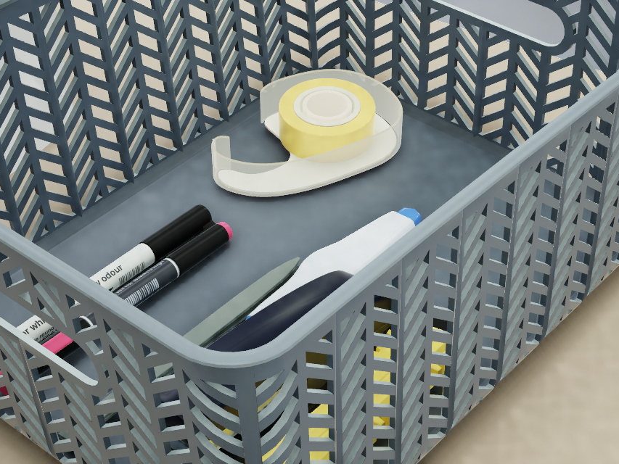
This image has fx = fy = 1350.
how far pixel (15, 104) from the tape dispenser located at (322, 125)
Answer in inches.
About 6.0 inches apart.

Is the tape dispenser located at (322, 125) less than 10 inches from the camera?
no

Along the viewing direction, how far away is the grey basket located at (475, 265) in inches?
18.9 inches from the camera.

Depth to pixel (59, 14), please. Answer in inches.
That's 22.8 inches.

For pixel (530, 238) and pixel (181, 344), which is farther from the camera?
Pixel (530, 238) is the farther one.

